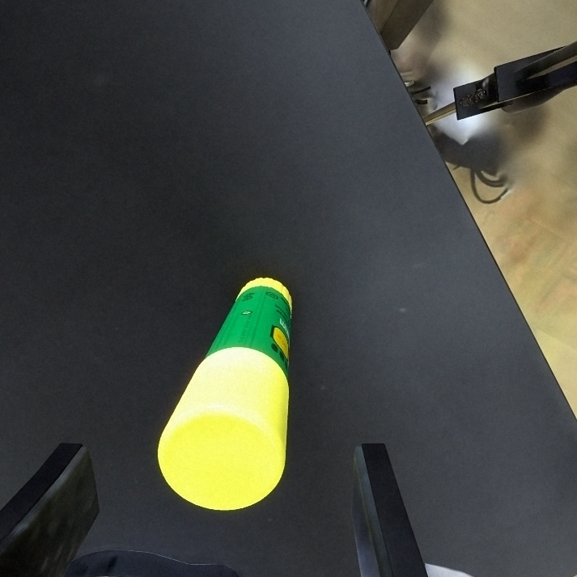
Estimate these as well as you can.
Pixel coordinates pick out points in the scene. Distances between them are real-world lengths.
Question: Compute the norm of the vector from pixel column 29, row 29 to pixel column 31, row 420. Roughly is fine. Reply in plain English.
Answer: A string stretched from pixel column 29, row 29 to pixel column 31, row 420 would measure 21cm.

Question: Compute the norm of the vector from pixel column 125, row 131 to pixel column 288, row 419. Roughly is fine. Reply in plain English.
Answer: A string stretched from pixel column 125, row 131 to pixel column 288, row 419 would measure 18cm.

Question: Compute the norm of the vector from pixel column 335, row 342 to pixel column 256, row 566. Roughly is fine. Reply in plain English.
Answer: A string stretched from pixel column 335, row 342 to pixel column 256, row 566 would measure 18cm.

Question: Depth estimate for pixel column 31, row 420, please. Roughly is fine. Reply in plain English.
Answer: In camera coordinates, pixel column 31, row 420 has a depth of 22cm.

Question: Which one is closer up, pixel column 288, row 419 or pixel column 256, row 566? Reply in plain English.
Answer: In the comparison between pixel column 288, row 419 and pixel column 256, row 566, the closer to the camera is pixel column 288, row 419.

